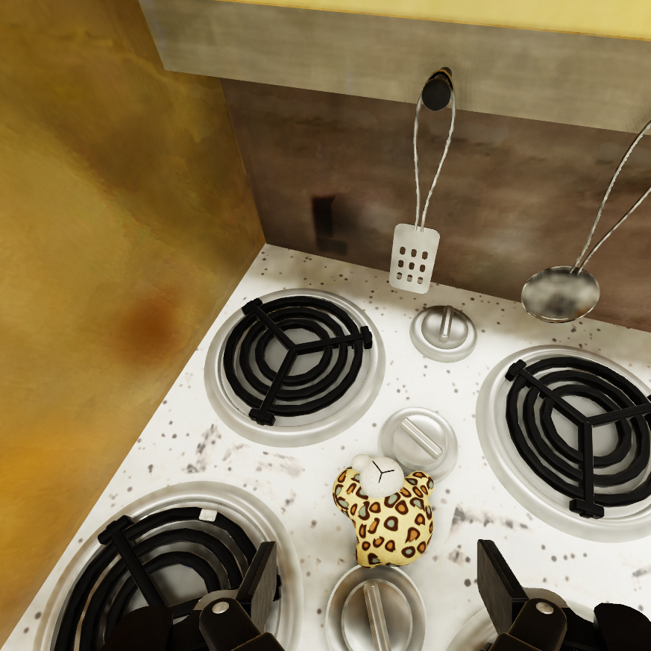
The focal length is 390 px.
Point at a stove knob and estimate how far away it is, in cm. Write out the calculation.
Pixel: (446, 339)
Opposite edges: (409, 334), (477, 334)
Size in the image = 477 − 409 = 68 px
True size ≈ 5.2 cm
Depth = focal length × true size / size in the image = 390 × 5.2 / 68 = 29.8 cm
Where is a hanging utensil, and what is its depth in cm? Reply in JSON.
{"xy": [550, 287], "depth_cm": 23.4}
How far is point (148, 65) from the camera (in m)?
0.197
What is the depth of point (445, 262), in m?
0.314
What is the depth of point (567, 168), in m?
0.227
